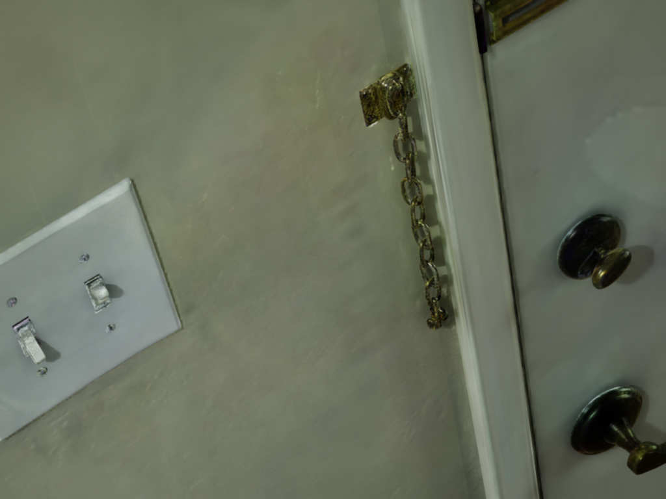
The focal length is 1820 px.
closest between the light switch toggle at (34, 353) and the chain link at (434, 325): The light switch toggle.
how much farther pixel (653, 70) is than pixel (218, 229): 0.157 m.
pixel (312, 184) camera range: 1.071 m.
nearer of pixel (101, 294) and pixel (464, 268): Pixel (101, 294).
